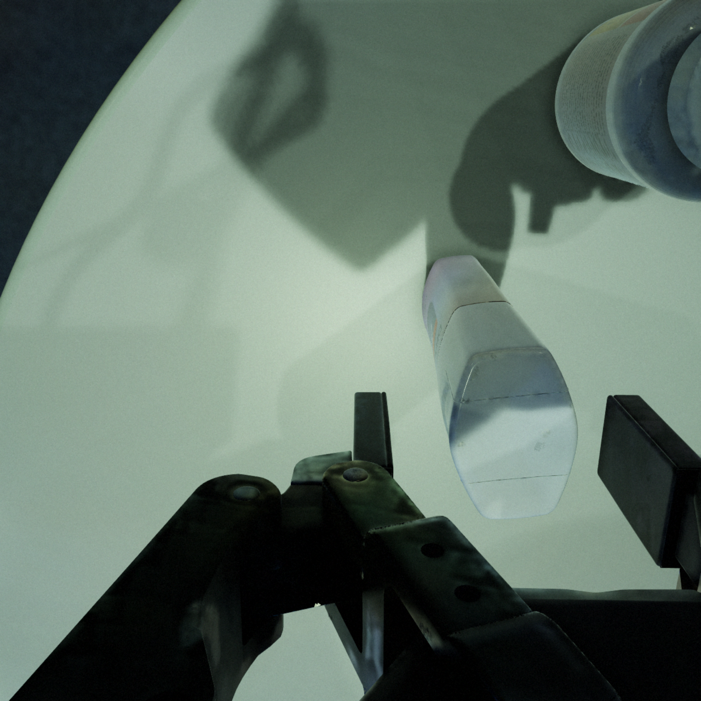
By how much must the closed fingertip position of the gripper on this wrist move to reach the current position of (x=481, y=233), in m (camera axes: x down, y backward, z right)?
(-0.063, -0.101, 0.016)

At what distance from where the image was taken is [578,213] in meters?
0.266

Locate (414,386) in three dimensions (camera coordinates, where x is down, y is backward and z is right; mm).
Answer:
(15, -291, 26)

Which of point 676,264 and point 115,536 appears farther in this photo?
point 115,536

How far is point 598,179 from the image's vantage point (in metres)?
0.262

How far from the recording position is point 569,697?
6.7 cm

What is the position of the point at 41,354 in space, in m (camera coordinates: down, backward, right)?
(0.002, -0.290, -0.127)

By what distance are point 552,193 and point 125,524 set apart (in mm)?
229

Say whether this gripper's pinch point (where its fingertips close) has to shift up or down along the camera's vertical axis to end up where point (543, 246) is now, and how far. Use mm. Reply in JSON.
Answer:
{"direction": "up", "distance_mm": 58}

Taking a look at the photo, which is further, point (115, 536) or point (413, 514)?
point (115, 536)

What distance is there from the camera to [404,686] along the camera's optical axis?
0.257 feet

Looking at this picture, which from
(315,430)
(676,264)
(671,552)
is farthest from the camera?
(315,430)

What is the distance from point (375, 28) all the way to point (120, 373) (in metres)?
0.167

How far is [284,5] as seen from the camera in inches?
9.64

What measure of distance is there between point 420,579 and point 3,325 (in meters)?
0.253

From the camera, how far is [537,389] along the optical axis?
165 mm

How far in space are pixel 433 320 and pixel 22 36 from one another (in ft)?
4.154

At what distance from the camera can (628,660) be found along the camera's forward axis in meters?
0.082

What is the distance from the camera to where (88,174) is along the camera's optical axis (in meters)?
0.266

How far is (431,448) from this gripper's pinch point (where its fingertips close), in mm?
134

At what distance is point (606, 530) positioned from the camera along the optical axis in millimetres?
311

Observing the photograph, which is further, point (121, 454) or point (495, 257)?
point (121, 454)

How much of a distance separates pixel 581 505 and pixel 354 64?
0.669 ft

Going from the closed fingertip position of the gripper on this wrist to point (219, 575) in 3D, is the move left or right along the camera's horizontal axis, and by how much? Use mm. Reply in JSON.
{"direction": "left", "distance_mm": 51}

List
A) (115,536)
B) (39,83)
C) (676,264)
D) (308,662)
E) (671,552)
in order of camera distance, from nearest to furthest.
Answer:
(671,552) < (676,264) < (115,536) < (308,662) < (39,83)

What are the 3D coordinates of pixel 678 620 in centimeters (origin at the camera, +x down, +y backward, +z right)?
(3.4, -8.9, 4.1)

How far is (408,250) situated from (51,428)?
0.554 feet
